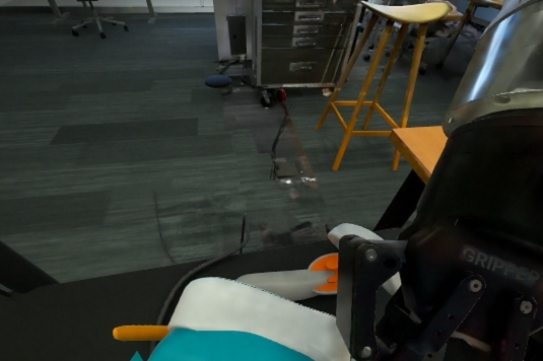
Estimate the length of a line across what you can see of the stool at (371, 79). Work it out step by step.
Physical size ≈ 40.9 cm
Endpoints: (345, 69), (412, 96)
Apparent size = √((412 − 345)² + (96 − 69)²) = 72 px
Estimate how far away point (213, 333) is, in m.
0.180
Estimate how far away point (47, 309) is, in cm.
29.1
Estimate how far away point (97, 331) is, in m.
0.277
